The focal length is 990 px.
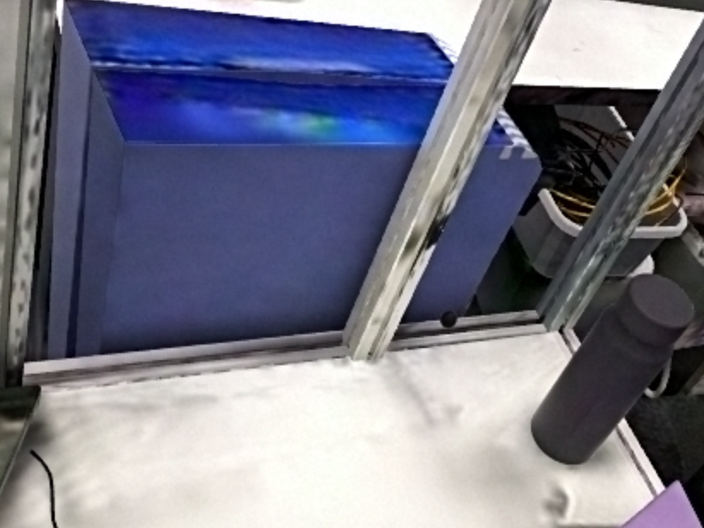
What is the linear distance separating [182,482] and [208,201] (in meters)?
0.258

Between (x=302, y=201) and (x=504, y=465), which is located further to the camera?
(x=504, y=465)

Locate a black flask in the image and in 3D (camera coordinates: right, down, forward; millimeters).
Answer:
(646,333), at (273, 64, 898)

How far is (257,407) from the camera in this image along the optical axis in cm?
99.6

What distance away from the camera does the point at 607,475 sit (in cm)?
105.2

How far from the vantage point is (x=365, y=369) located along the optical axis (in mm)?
1066

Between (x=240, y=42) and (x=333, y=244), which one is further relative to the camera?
(x=333, y=244)

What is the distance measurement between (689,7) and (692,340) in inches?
28.39

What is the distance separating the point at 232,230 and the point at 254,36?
0.612 ft

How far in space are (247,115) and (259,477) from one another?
33.8cm

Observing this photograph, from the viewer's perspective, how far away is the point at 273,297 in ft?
3.402

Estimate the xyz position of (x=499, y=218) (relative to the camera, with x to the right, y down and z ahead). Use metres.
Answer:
(0.158, -0.049, 1.049)

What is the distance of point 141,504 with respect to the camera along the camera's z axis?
35.12 inches

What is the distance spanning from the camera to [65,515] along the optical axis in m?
0.868

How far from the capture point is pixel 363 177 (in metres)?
0.921

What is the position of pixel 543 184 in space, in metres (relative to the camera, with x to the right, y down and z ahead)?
(0.299, -0.124, 1.521)

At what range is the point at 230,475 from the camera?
0.935 meters

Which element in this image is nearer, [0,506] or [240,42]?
[0,506]
